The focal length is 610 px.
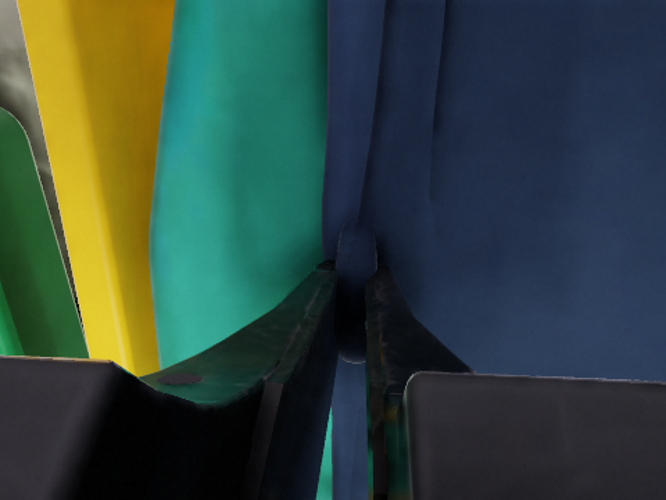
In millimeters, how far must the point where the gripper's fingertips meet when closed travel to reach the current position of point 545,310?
49

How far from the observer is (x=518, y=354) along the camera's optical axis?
0.151 m

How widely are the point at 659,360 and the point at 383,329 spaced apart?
0.286 feet

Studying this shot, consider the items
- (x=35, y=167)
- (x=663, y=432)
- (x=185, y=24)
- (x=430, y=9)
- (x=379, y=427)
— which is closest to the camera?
(x=663, y=432)

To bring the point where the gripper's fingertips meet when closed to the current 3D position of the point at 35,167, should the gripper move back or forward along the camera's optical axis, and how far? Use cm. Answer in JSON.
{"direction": "forward", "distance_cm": 7.5}

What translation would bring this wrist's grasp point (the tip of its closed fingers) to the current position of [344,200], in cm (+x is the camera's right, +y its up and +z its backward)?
(-0.2, 1.4, -0.3)

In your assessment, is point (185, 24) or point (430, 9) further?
point (185, 24)

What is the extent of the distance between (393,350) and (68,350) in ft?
0.551

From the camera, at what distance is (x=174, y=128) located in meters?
0.150

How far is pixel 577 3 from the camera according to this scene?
121 millimetres

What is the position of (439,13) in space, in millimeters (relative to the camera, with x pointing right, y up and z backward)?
(22, 49, -126)

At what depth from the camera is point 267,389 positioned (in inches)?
3.03

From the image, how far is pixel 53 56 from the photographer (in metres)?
0.141

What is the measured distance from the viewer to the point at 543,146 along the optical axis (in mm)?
133

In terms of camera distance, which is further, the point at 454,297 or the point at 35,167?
the point at 35,167

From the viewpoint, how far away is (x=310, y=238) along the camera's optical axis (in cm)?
14.8

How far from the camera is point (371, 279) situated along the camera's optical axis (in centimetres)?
13.2

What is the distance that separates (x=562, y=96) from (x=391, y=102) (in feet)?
0.120

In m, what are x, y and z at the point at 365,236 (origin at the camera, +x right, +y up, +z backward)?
(0.007, 0.003, -0.138)

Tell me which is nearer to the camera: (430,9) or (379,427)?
(379,427)

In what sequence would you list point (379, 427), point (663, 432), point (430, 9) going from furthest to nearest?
point (430, 9) > point (379, 427) > point (663, 432)

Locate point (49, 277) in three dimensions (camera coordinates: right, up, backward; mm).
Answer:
(-97, -9, -215)

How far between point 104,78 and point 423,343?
0.107 meters

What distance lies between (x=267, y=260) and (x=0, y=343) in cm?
8.0

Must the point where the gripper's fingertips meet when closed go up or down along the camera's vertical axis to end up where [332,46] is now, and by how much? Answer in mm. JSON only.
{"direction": "up", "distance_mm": 47}

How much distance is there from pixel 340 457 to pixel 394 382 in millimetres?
99

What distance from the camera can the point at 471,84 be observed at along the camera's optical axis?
129 millimetres
